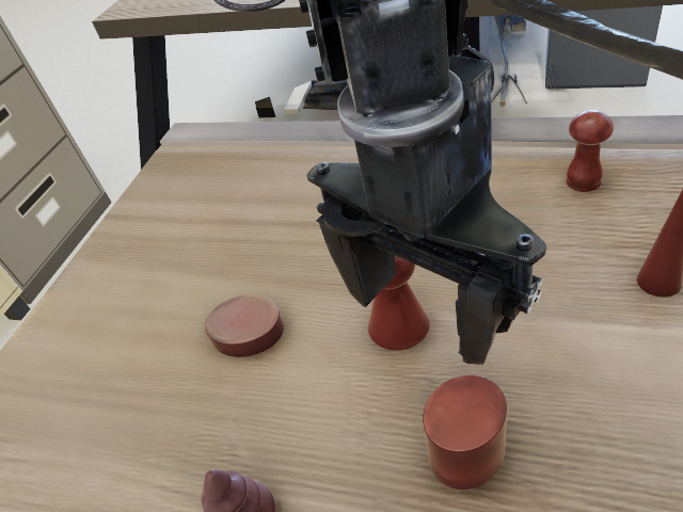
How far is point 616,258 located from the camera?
1.177 feet

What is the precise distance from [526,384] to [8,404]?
0.316 m

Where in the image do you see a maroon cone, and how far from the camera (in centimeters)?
[667, 283], 32.5 centimeters

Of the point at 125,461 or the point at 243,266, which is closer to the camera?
the point at 125,461

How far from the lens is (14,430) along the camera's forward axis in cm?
35.0

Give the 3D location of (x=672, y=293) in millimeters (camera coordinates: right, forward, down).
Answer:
(195, 330, 22)

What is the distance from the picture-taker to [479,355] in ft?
0.740

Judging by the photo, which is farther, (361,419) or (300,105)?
(300,105)

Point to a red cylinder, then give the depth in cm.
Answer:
(458, 417), 25.9 cm

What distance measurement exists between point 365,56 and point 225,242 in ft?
0.982

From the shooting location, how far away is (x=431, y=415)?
26.2cm

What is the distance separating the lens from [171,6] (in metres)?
0.458

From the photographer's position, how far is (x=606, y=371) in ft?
1.000

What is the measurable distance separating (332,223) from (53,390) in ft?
0.808

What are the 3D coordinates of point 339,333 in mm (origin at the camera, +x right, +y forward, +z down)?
(-1, 357, 48)

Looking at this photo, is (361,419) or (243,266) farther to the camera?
(243,266)

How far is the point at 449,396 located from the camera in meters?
0.267

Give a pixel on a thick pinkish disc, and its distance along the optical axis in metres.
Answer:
[240,334], 0.353 metres

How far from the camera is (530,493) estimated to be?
0.268 meters

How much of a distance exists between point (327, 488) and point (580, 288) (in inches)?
7.53
